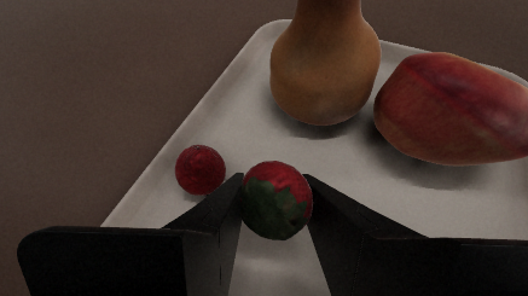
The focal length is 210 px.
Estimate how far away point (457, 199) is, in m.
0.128
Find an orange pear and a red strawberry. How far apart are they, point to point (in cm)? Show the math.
Orange pear: at (306, 67), depth ≈ 12.3 cm
Red strawberry: at (201, 176), depth ≈ 11.9 cm
Gap across the image ≈ 8.8 cm
Depth gap = 12.3 - 11.9 = 0.4 cm
Distance = √(gap across the image² + depth gap²) = √(8.8² + 0.4²) = 8.8 cm
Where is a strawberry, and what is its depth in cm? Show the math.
Pixel: (270, 199)
Edge pixels: (276, 160), (276, 240)
Size in the image = 240 - 160 = 80 px
Real size ≈ 3.1 cm
Depth = focal length · real size / size in the image = 210 · 3.1 / 80 = 8.1 cm
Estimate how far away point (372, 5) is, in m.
0.248
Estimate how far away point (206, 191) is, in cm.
12.5
